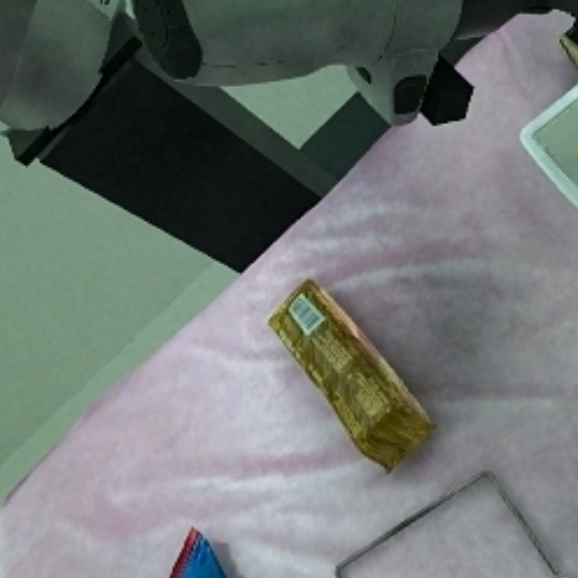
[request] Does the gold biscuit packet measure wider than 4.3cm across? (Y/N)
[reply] Y
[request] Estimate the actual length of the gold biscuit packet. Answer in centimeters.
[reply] 16.4
